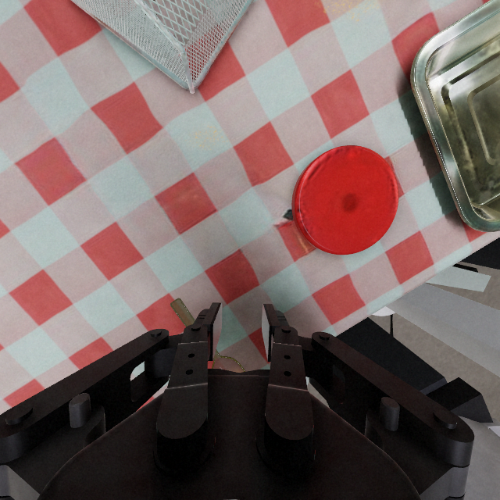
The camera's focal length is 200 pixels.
> What is the full left/right, up/down, forward/back move of the jaws toward the white wire mesh basket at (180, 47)?
A. 0.04 meters to the right; 0.18 meters down; 0.01 meters forward B. 0.04 meters to the right; 0.18 meters up; 0.01 meters forward C. 0.04 meters to the left; 0.18 meters down; 0.01 meters forward D. 0.04 meters to the left; 0.18 meters up; 0.01 meters forward
D
> Tell me whether the jaws would still fall short of the red round lid once pushed 0.1 meters along their axis.
A. Yes B. No
B
> Which is nearer the gripper, the surface at (234, 132) or the surface at (8, 292)?
A. the surface at (234, 132) B. the surface at (8, 292)
A
> how far left-right is the red round lid relative to the hand
A. 0.09 meters to the left B. 0.09 meters to the right
B
> Looking at this frame, how far are the fingertips from the surface at (246, 87)?
A. 0.19 meters B. 0.12 meters
A
